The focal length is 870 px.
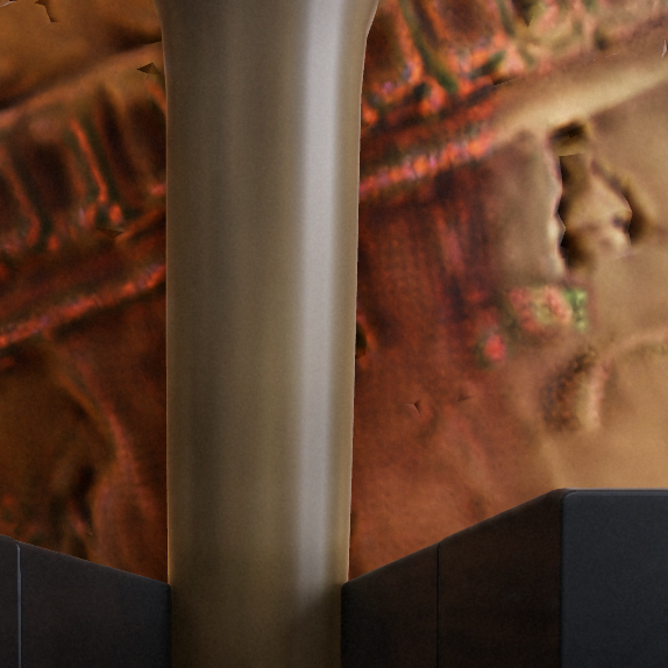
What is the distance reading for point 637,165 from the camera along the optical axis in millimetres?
114

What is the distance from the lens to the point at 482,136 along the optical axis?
0.374 feet

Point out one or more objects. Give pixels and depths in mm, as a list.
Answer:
- olive-brown handled chisel (258, 406): 90 mm

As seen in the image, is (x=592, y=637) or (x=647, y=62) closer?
(x=592, y=637)

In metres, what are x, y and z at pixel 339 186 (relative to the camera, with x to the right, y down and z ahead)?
(0.001, -0.016, 0.093)

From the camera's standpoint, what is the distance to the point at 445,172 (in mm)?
114

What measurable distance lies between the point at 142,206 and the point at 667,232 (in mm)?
68

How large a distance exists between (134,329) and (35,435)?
1.9 centimetres

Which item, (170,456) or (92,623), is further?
(170,456)

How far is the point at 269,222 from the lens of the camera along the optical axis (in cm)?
8.9

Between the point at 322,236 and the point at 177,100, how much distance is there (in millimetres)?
21

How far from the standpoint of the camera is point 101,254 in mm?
114

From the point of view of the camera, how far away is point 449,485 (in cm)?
11.2

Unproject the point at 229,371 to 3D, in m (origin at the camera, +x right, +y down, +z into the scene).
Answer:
(-0.011, 0.004, 0.090)

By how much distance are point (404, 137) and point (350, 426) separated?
4.1cm

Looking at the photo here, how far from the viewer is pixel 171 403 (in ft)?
0.310

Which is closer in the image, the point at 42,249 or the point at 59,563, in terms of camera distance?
the point at 59,563

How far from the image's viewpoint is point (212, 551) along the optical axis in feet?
0.296
